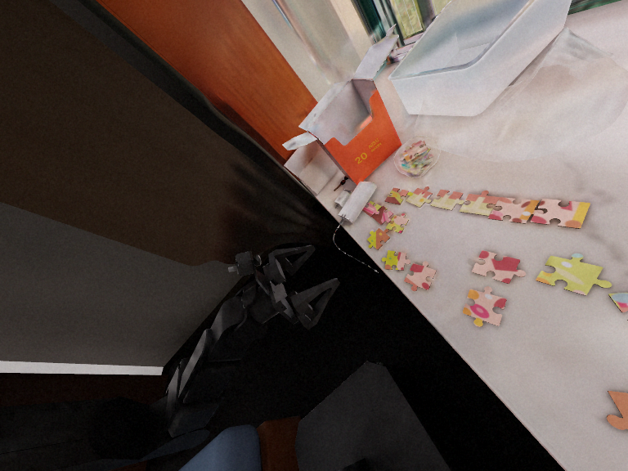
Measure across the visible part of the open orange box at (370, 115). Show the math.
Real span ≈ 29.8 cm
Endpoints: (337, 82), (401, 145)
Span in pixels = sqrt((401 - 337)^2 + (145 - 82)^2) = 90 px
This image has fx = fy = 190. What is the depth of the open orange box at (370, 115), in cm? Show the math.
Distance from the camera = focal length * real span / span in pixels = 190 * 29.8 / 90 = 62.9 cm
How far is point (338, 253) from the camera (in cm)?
162.7
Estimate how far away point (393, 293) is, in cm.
115.8
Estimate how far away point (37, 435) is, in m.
0.26
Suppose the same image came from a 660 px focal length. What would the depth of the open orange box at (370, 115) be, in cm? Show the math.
Distance from the camera = focal length * real span / span in pixels = 660 * 29.8 / 90 = 218.5 cm
